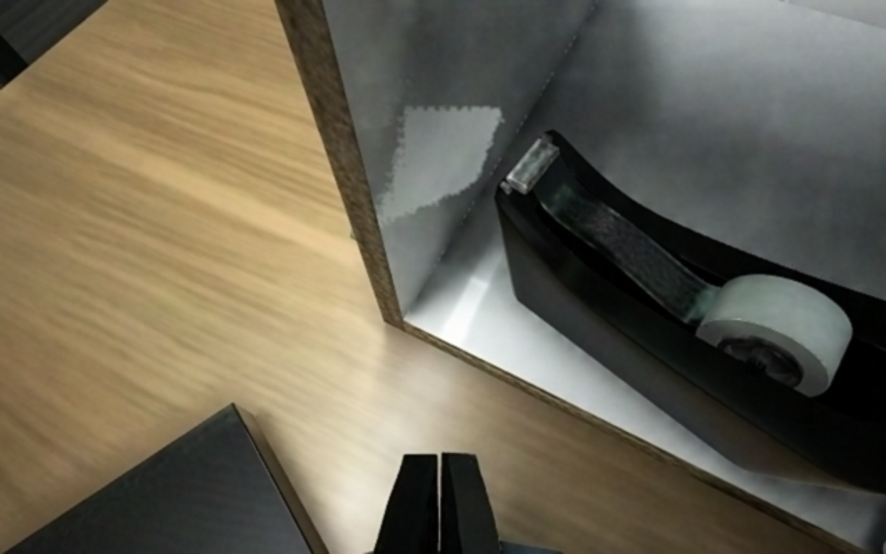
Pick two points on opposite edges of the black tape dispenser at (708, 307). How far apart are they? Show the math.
Actual span ≈ 6.6 cm
Opposite edges: (657, 407), (738, 249)
Span in pixels = √((738 - 657)² + (407 - 249)²) = 178 px
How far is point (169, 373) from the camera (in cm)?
23.5
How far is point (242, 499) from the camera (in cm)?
18.6
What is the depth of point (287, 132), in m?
0.300
